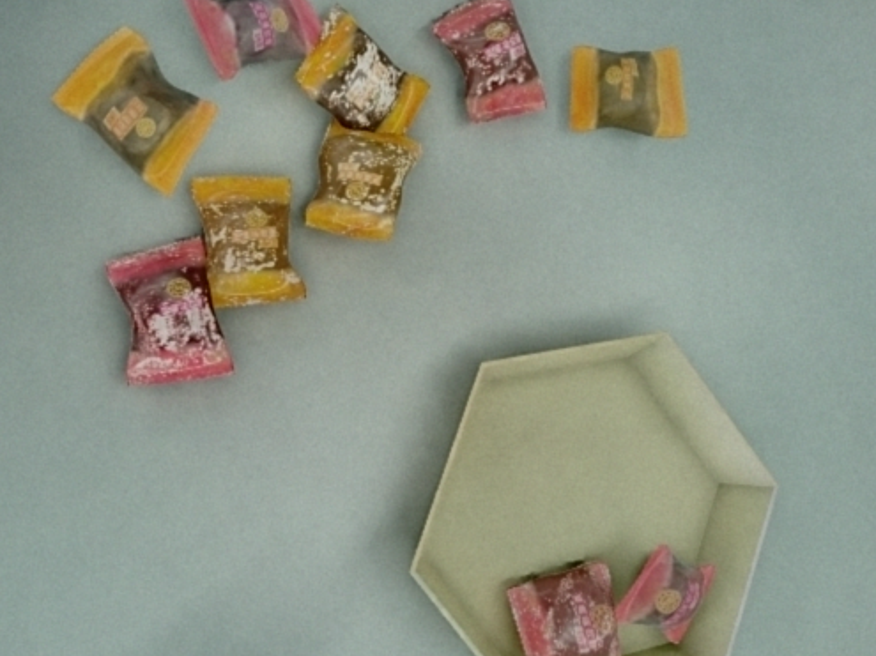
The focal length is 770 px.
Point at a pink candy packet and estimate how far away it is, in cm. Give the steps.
Position in the image: (468, 34)
Endpoints: (467, 3), (513, 114)
Size in pixels = sqrt((513 - 467)^2 + (114 - 3)^2) = 120 px
Physical size ≈ 7.0 cm
Depth = focal length * physical size / size in pixels = 770 * 7.0 / 120 = 44.9 cm
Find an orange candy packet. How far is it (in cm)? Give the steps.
Position in the image: (368, 73)
Endpoints: (316, 44), (410, 127)
Size in pixels = sqrt((410 - 316)^2 + (127 - 44)^2) = 125 px
Physical size ≈ 6.9 cm
Depth = focal length * physical size / size in pixels = 770 * 6.9 / 125 = 42.5 cm
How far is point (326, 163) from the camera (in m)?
0.42
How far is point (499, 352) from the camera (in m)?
0.45
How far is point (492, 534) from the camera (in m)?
0.44
